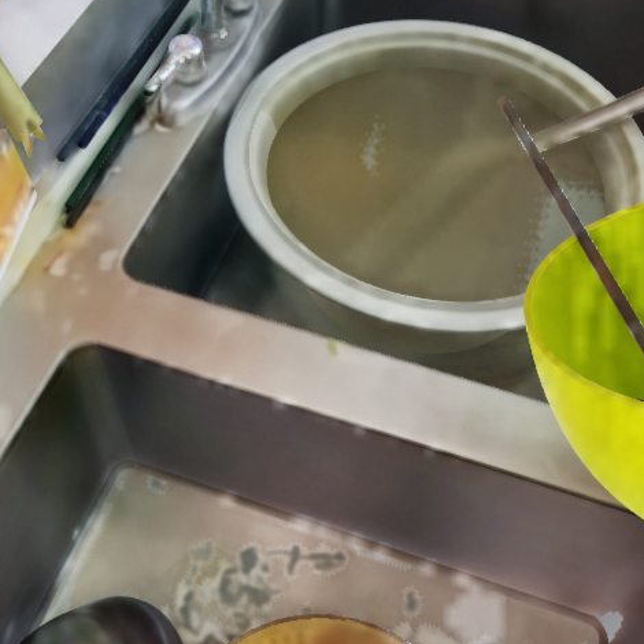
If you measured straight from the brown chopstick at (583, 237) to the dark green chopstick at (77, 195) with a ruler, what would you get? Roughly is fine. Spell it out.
Thirty-five centimetres

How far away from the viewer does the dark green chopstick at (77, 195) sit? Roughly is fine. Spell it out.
Sixty centimetres

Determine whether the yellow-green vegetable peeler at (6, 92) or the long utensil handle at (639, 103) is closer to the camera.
The yellow-green vegetable peeler

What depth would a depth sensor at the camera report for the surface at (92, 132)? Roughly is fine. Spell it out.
Sixty-two centimetres

